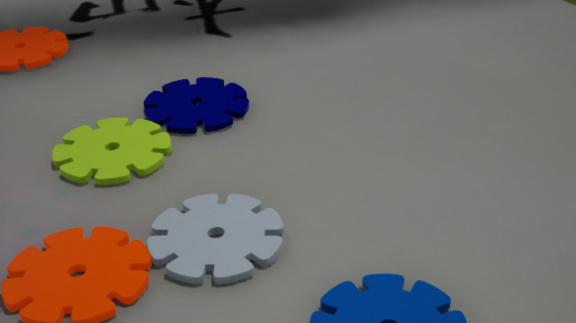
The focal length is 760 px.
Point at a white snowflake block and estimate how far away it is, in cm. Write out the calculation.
Pixel: (188, 232)
Edges: (147, 238), (282, 238)
Size in pixels = 282 - 147 = 135 px
Actual size: about 3.3 cm
Depth = focal length * actual size / size in pixels = 760 * 3.3 / 135 = 18.6 cm
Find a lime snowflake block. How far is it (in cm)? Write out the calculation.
Pixel: (72, 160)
Edges: (53, 162), (170, 139)
Size in pixels = sqrt((170 - 53)^2 + (162 - 139)^2) = 119 px
Actual size: about 3.3 cm
Depth = focal length * actual size / size in pixels = 760 * 3.3 / 119 = 21.1 cm
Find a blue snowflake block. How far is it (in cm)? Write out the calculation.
Pixel: (183, 119)
Edges: (143, 111), (248, 99)
Size in pixels = sqrt((248 - 143)^2 + (111 - 99)^2) = 106 px
Actual size: about 3.3 cm
Depth = focal length * actual size / size in pixels = 760 * 3.3 / 106 = 23.7 cm
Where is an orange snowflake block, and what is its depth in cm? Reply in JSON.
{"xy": [26, 52], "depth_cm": 27.2}
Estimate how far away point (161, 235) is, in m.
0.19
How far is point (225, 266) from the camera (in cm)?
17.6
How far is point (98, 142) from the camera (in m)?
0.22
